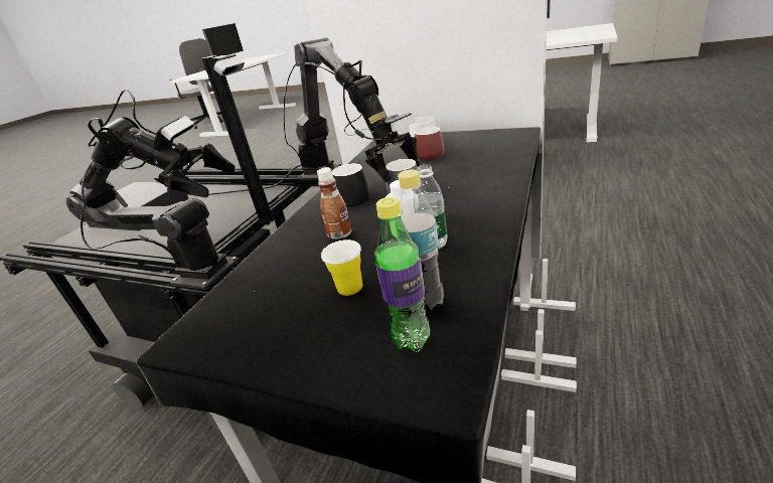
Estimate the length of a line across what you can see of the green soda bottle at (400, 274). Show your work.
Actual size: about 5.9 cm
Edges: (378, 278), (421, 271)
Apparent size = sqrt((421 - 378)^2 + (278 - 271)^2) = 44 px
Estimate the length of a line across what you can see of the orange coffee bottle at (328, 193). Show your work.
Actual size: about 16.8 cm
Edges: (322, 168), (341, 239)
Apparent size = sqrt((341 - 322)^2 + (239 - 168)^2) = 73 px
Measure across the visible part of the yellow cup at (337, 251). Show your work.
Actual size: about 6.9 cm
Edges: (322, 251), (359, 251)
Apparent size = 359 - 322 = 37 px
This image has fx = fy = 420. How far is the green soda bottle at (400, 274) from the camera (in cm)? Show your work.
Distance from the camera = focal length * actual size / apparent size = 420 * 5.9 / 44 = 56.3 cm
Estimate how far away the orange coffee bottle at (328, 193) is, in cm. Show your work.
Distance from the camera = focal length * actual size / apparent size = 420 * 16.8 / 73 = 96.7 cm
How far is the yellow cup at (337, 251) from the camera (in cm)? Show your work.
Distance from the camera = focal length * actual size / apparent size = 420 * 6.9 / 37 = 78.3 cm
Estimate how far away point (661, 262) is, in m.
1.889
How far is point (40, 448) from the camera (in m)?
1.553
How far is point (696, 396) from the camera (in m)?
1.311
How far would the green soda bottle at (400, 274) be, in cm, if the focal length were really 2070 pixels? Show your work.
Distance from the camera = focal length * actual size / apparent size = 2070 * 5.9 / 44 = 277.6 cm
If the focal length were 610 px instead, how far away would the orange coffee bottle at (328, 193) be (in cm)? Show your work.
Distance from the camera = focal length * actual size / apparent size = 610 * 16.8 / 73 = 140.4 cm
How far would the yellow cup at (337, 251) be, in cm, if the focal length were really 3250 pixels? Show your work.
Distance from the camera = focal length * actual size / apparent size = 3250 * 6.9 / 37 = 606.1 cm
